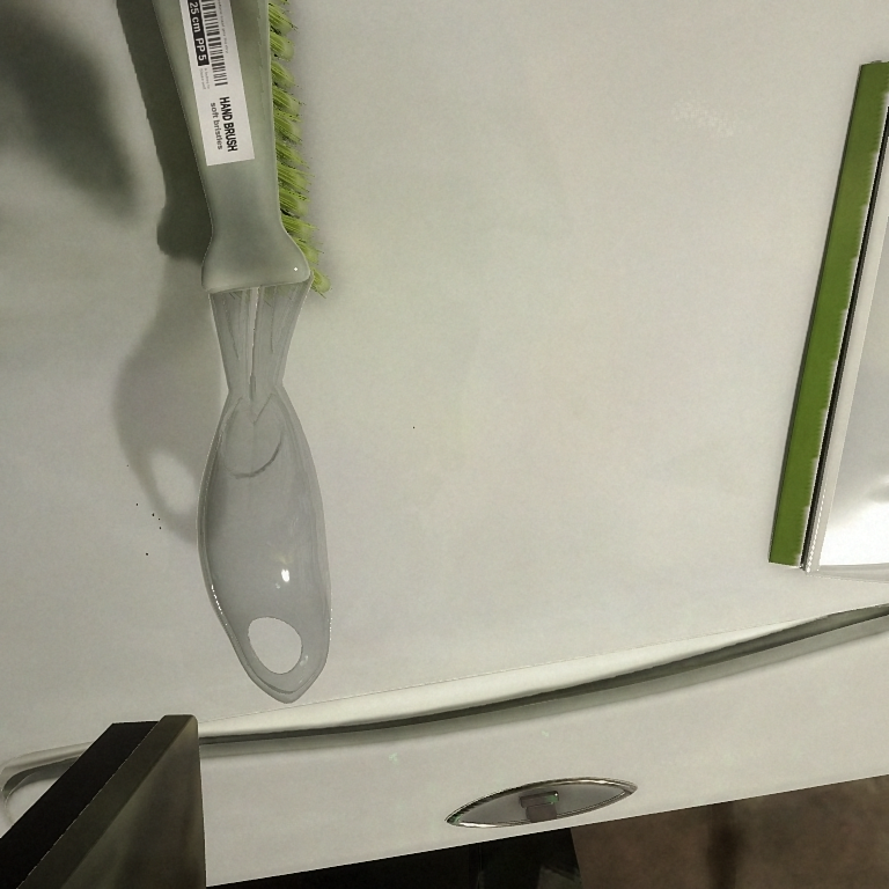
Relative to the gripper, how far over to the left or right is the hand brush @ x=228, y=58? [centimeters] That's 8.0 cm left.
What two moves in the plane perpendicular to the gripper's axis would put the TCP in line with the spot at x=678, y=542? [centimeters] The gripper should go 9.0 cm right and 3.0 cm down.
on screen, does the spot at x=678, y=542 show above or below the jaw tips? In the picture, the spot at x=678, y=542 is above the jaw tips.
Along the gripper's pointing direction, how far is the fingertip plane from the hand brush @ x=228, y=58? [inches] 7.3 in from the fingertips.
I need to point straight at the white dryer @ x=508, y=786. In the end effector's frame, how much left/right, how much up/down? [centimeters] Shift 2.3 cm right and 16.7 cm down.
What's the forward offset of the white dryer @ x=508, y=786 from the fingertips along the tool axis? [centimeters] Still 28.7 cm.
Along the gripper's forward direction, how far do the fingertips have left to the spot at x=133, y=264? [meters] Approx. 0.241 m.
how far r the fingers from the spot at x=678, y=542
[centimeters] The gap is 25.7 cm.
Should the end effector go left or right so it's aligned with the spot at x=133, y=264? It's left for the spot at x=133, y=264.
